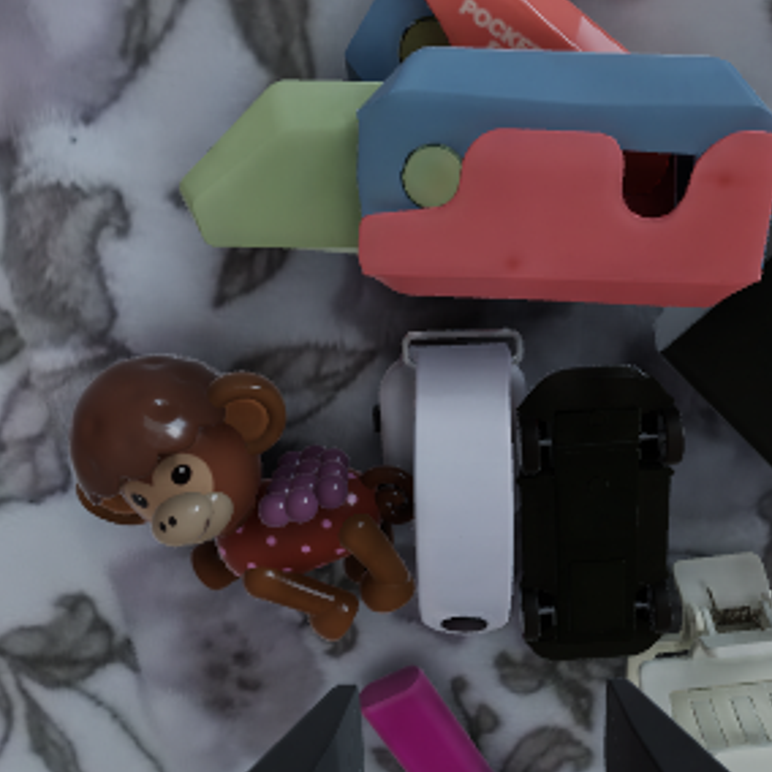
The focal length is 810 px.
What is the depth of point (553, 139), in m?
0.135
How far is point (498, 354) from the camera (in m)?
0.174
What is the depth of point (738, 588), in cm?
20.8
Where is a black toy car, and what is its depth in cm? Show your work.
Location: (572, 528)
Edge pixels: (521, 512), (668, 512)
Size in the image = 668 - 521 = 147 px
Physical size: about 3.3 cm
Distance from the camera = focal length * physical size / size in the image = 810 * 3.3 / 147 = 18.2 cm
